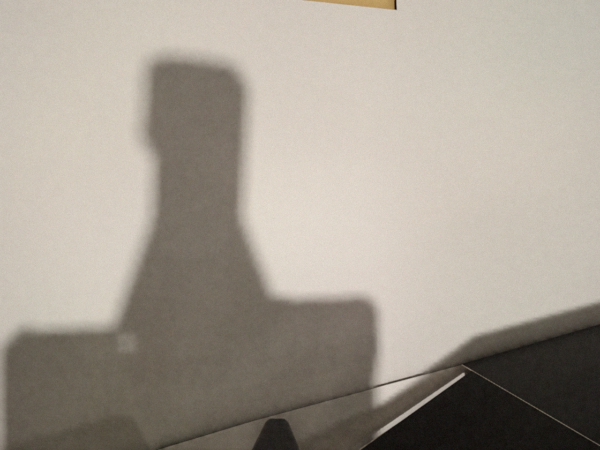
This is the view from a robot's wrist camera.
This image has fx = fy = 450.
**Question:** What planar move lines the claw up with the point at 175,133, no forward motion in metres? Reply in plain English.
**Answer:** Correction is 0.030 m to the left and 0.061 m up.

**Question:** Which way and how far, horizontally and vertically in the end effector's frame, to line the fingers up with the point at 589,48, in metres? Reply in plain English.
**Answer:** To line the gripper up with the point at 589,48 in its own frame, it should move 0.116 m to the right and 0.086 m up.

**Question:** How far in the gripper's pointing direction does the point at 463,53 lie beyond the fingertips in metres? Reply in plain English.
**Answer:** 0.085 m.

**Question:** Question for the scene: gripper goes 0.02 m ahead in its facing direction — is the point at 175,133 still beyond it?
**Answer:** yes

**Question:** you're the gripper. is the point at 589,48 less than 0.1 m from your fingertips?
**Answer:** no

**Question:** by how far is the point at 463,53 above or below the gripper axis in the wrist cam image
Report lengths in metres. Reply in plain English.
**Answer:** That's 0.084 m up, gripper frame.

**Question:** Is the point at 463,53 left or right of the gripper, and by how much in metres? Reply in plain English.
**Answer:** 0.064 m to the right, approximately.

